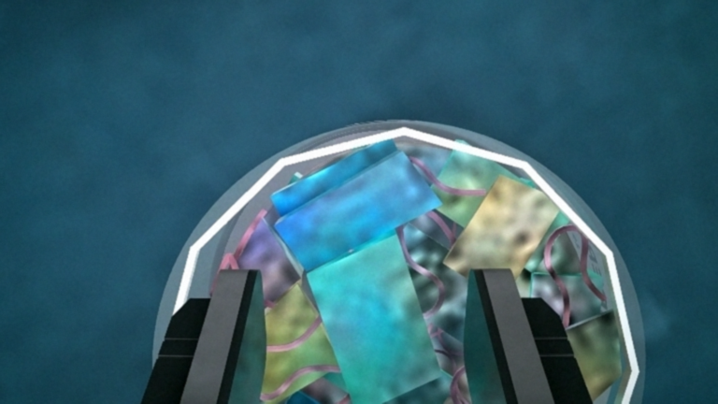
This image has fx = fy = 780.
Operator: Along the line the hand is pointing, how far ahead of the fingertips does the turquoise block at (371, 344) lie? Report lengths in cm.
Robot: The turquoise block at (371, 344): 1.4 centimetres.
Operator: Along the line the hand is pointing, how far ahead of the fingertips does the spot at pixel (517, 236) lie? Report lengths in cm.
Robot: The spot at pixel (517, 236): 2.4 centimetres.
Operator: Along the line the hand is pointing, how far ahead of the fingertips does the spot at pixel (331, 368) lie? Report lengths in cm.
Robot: The spot at pixel (331, 368): 1.3 centimetres.
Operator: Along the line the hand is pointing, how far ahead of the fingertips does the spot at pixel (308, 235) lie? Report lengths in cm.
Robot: The spot at pixel (308, 235): 2.5 centimetres.
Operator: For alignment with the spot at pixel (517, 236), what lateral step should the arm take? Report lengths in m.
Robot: Best guess: 0.031 metres to the right.
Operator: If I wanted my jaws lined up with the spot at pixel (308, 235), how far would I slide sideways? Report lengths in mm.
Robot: Roughly 11 millimetres to the left for the spot at pixel (308, 235).
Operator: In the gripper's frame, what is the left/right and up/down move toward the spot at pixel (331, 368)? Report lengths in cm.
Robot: Aligning the claw with the spot at pixel (331, 368) in the end effector's frame takes 0.7 centimetres to the left and 2.1 centimetres down.
